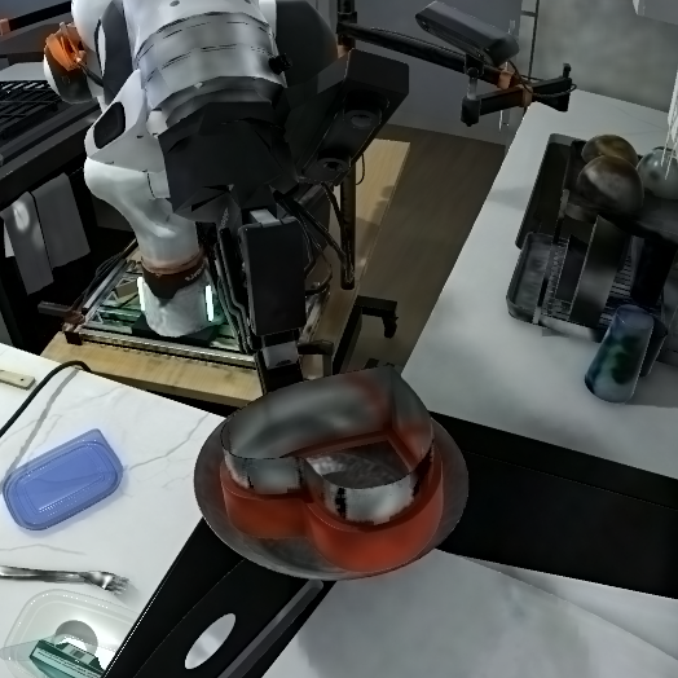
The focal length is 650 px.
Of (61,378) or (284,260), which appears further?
(61,378)

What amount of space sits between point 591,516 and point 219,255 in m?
0.276

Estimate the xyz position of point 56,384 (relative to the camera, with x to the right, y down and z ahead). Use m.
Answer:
(-0.436, 0.065, 0.944)

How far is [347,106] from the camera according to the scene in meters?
0.358

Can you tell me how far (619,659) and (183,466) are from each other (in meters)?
0.646

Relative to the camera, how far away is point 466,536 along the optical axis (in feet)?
1.209

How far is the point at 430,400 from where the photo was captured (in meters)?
0.931

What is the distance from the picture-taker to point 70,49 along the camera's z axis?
0.699 meters

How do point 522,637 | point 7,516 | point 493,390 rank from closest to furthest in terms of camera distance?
point 522,637, point 7,516, point 493,390

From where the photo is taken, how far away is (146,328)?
4.180 ft

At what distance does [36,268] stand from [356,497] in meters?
1.863

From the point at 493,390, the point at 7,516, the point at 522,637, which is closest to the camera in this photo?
the point at 522,637

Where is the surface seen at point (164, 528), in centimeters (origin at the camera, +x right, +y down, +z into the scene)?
(-21.0, 22.8, 74.8)

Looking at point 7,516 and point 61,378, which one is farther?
point 61,378

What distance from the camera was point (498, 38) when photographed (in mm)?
695

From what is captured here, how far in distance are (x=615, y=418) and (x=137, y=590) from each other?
2.303 feet

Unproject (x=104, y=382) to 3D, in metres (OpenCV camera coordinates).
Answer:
(-0.357, 0.062, 0.950)

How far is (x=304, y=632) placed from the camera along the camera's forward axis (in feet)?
0.979

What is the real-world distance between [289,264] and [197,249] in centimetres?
92.7

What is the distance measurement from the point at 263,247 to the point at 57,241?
1813mm

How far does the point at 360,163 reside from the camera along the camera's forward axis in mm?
1945

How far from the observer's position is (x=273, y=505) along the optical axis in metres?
0.268
